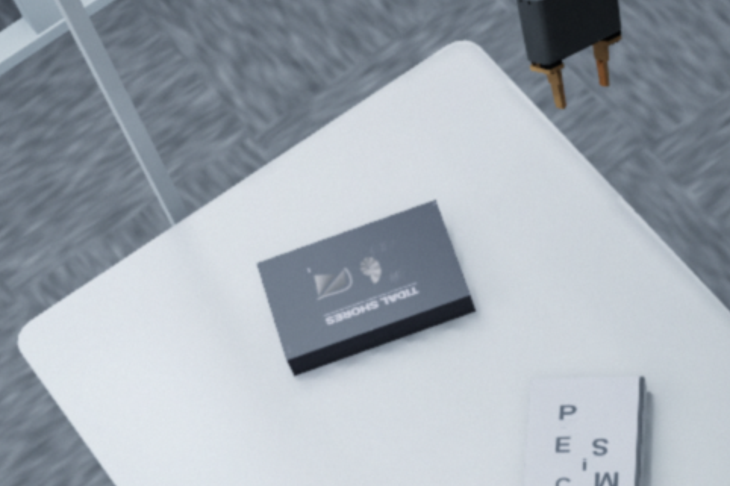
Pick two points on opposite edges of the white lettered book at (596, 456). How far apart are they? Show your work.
Actual size: about 15.6 cm
Edges: (525, 453), (643, 458)
Apparent size = sqrt((643 - 525)^2 + (458 - 453)^2) = 118 px
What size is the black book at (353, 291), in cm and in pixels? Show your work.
Actual size: about 26.4 cm
Edges: (274, 320), (455, 255)
Apparent size = sqrt((455 - 274)^2 + (320 - 255)^2) = 192 px
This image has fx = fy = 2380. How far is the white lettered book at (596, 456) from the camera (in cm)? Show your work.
Distance = focal length * actual size / apparent size = 2380 * 15.6 / 118 = 314.6 cm
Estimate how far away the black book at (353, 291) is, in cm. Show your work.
Distance = focal length * actual size / apparent size = 2380 * 26.4 / 192 = 327.2 cm
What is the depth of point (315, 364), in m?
3.262
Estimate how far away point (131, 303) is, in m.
3.373
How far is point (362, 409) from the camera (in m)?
3.228
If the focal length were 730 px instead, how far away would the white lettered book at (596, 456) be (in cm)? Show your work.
Distance = focal length * actual size / apparent size = 730 * 15.6 / 118 = 96.5 cm
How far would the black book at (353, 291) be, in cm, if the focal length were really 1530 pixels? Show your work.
Distance = focal length * actual size / apparent size = 1530 * 26.4 / 192 = 210.4 cm
